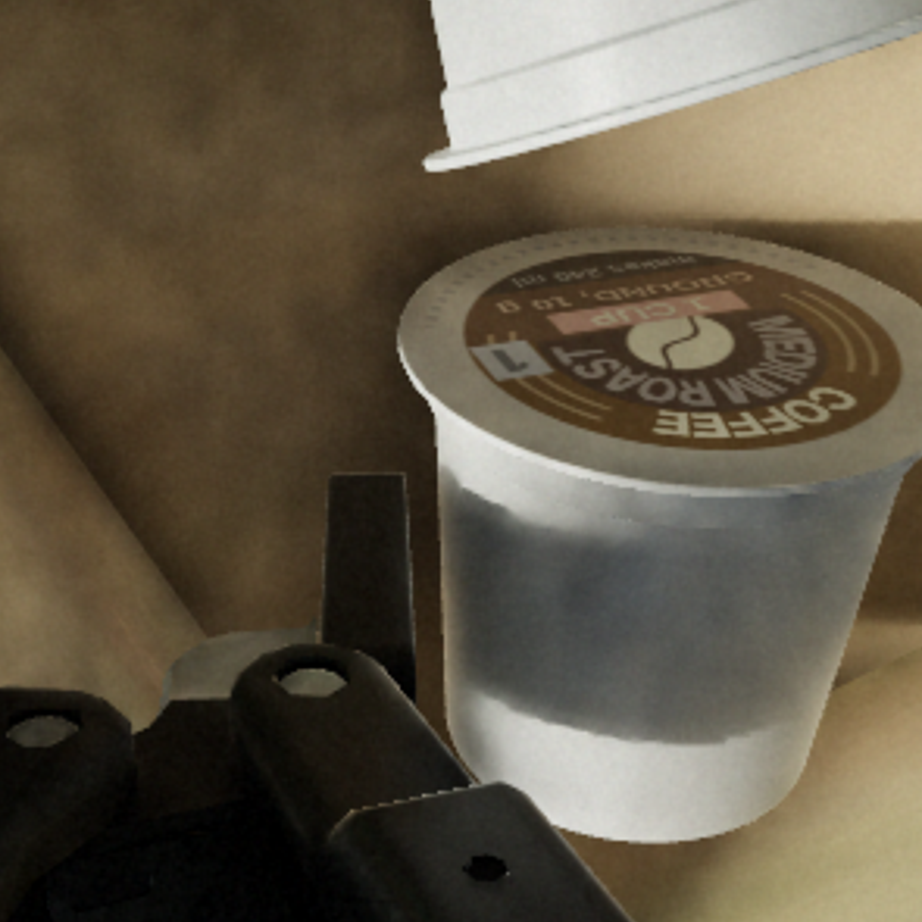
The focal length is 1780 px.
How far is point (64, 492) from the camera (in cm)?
18.3
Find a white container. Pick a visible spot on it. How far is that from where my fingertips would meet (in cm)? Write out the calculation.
Where the fingertips would meet: at (666, 568), depth ≈ 17.2 cm
White container: at (701, 451), depth ≈ 14.3 cm
Forward = object depth - fingertip depth = 14.3 - 17.2 = -2.9 cm
Right of the fingertips ≈ -0.2 cm
Down from the fingertips ≈ -0.8 cm
Distance = √(forward² + right² + down²) = √((-2.9)² + (-0.2)² + (-0.8)²) = 3.0 cm
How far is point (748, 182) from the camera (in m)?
0.178
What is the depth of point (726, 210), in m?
0.180
